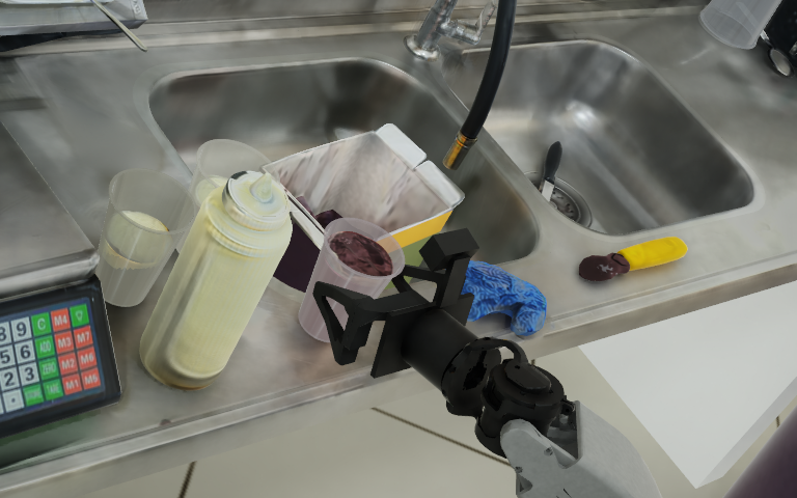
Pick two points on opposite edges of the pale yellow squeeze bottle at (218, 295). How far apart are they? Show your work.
True size ≈ 7.5 cm
Opposite edges: (170, 273), (253, 311)
Size in the image = √((253 − 170)² + (311 − 273)²) = 91 px
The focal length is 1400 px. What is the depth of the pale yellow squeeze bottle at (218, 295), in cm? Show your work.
Distance = focal length × true size / size in the image = 1400 × 7.5 / 91 = 115.4 cm
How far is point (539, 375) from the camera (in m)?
1.16
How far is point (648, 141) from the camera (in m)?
2.03
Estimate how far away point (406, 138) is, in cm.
157.0
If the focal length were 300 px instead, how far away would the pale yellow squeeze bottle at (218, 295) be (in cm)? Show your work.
Distance = focal length × true size / size in the image = 300 × 7.5 / 91 = 24.7 cm
